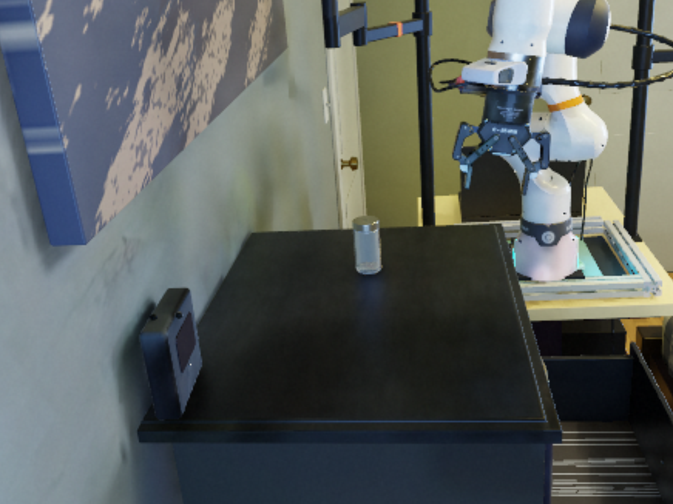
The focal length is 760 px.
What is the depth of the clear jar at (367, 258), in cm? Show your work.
Physical size ≈ 7.2 cm
Endpoints: (366, 232), (369, 274)
Size in pixels = √((369 − 366)² + (274 − 232)²) = 42 px
Distance = focal length × physical size ÷ size in pixels = 760 × 7.2 ÷ 42 = 130.3 cm
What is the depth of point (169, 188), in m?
1.06
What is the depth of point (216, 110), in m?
1.17
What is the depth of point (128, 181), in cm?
82.3
